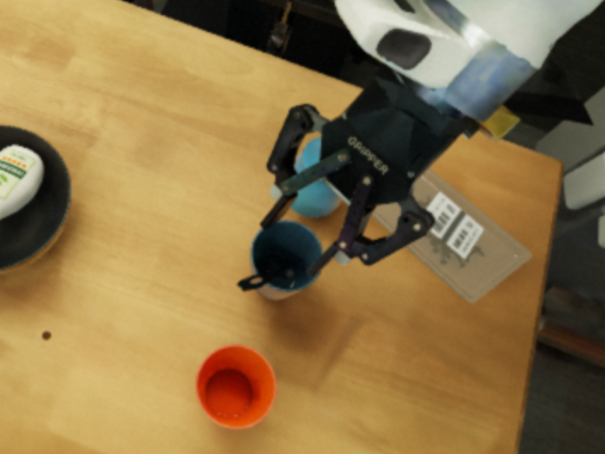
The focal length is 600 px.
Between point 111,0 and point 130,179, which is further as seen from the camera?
point 111,0

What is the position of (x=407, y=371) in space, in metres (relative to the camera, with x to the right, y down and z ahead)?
(0.113, 0.160, 0.699)

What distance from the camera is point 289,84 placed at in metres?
0.798

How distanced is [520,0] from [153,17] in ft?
1.855

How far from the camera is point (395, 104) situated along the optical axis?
0.404 m

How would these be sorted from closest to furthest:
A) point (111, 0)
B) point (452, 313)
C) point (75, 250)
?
point (75, 250)
point (452, 313)
point (111, 0)

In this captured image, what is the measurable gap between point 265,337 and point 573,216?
3.129ft

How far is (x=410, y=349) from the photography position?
70.9 cm

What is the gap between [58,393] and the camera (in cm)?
61.3

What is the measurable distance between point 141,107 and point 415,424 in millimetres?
492

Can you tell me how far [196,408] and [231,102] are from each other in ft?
1.243

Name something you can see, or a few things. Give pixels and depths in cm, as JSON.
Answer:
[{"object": "white bottle", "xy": [2, 192], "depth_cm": 59.9}, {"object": "orange cup", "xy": [231, 402], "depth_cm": 64.4}]

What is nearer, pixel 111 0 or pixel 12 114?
pixel 12 114

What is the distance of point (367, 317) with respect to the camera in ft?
2.333

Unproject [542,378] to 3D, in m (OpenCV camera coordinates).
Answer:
(0.561, 0.356, 1.531)

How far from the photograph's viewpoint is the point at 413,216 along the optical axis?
0.447 meters

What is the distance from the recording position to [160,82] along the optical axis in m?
0.761

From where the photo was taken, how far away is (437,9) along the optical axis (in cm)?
38.0
